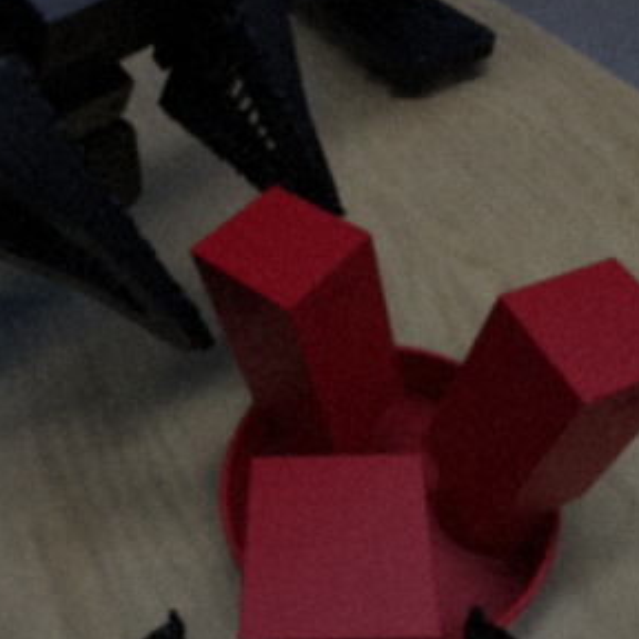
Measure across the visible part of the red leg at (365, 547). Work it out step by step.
Real span ≈ 3.5 cm
Endpoints: (244, 549), (432, 546)
Apparent span = √((432 - 244)² + (549 - 546)²) = 188 px
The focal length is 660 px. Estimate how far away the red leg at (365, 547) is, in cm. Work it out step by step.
Depth = focal length × real span / apparent span = 660 × 3.5 / 188 = 12.3 cm
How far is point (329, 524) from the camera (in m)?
0.126
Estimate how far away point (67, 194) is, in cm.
14.8
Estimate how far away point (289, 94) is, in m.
0.188
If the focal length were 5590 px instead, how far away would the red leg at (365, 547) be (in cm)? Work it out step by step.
Depth = focal length × real span / apparent span = 5590 × 3.5 / 188 = 104.1 cm
